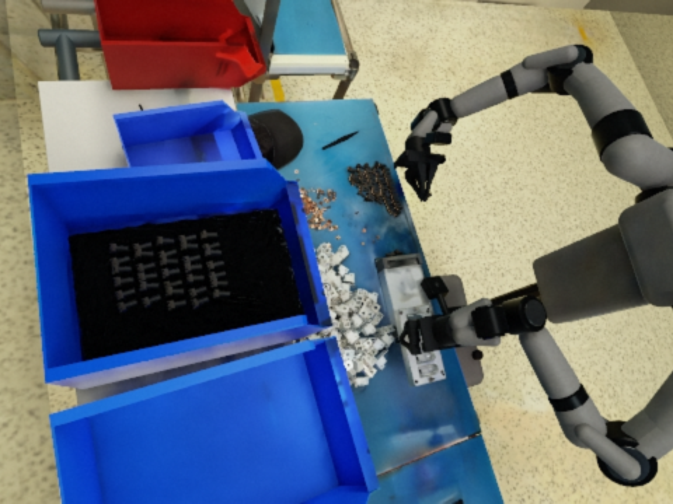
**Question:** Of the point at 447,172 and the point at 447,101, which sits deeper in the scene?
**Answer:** the point at 447,172

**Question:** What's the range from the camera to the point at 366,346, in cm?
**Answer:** 95.3 cm

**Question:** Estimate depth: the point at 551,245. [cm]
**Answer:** 236.9 cm

